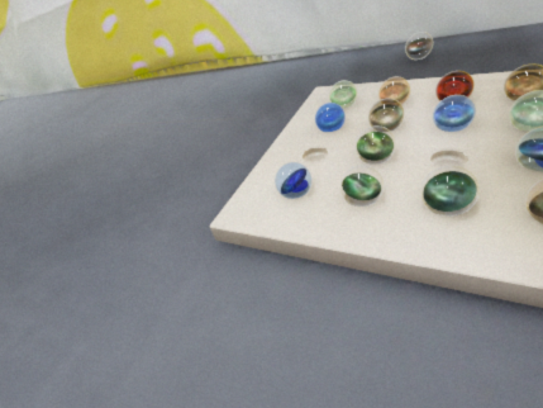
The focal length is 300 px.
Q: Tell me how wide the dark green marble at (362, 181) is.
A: Close to 1.3 cm.
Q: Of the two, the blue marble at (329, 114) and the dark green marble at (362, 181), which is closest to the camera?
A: Closer: the dark green marble
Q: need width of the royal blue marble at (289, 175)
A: Something like 1.3 cm.
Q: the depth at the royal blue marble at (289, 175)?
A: Maybe 10.6 cm.
